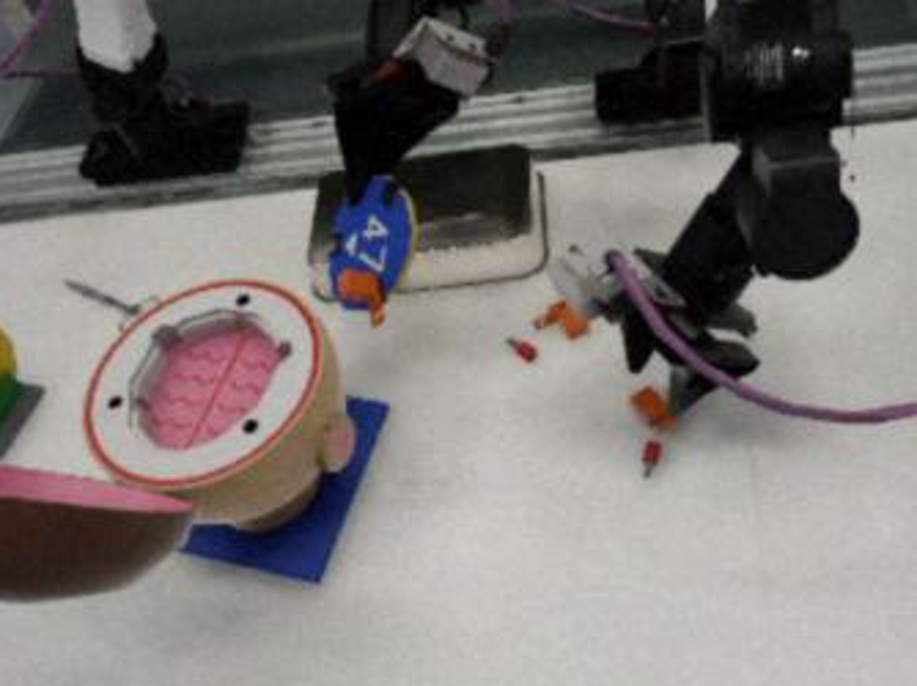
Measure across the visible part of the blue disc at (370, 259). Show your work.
Actual size ≈ 11.3 cm
Edges: (362, 312), (383, 176)
Size in the image = √((383 − 362)² + (312 − 176)²) = 138 px
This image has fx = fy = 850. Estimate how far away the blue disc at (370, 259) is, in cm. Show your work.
Distance = focal length × actual size / size in the image = 850 × 11.3 / 138 = 69.6 cm
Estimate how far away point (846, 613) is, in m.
0.59
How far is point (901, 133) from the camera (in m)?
0.83
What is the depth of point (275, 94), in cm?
104.7
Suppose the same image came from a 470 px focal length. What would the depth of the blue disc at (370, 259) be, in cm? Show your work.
Distance = focal length × actual size / size in the image = 470 × 11.3 / 138 = 38.5 cm
